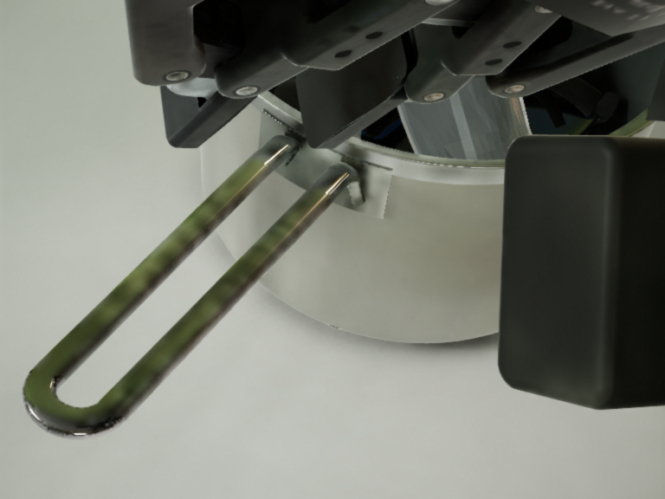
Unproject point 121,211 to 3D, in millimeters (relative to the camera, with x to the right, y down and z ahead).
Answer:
(-78, -14, 523)

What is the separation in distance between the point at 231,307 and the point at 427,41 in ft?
0.322

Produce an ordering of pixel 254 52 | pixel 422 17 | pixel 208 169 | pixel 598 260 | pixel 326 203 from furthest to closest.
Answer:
1. pixel 208 169
2. pixel 326 203
3. pixel 254 52
4. pixel 422 17
5. pixel 598 260

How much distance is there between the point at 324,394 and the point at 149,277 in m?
0.132

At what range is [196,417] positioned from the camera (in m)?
0.470

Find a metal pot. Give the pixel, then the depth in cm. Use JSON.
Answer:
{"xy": [385, 266], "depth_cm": 45.5}

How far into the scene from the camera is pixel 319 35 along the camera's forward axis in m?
0.265

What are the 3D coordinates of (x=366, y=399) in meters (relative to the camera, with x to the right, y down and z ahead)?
(0.012, 0.051, 0.481)

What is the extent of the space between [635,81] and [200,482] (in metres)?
0.211

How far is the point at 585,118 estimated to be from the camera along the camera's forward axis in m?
0.530

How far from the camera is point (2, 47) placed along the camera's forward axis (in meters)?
0.573

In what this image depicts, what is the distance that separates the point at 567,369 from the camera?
151 mm

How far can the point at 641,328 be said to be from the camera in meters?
0.147

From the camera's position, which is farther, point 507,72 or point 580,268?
point 507,72

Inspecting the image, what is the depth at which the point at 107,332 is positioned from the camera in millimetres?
348

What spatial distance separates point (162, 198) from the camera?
1.737 feet

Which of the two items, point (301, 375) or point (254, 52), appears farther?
point (301, 375)

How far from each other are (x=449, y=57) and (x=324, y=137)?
58 millimetres
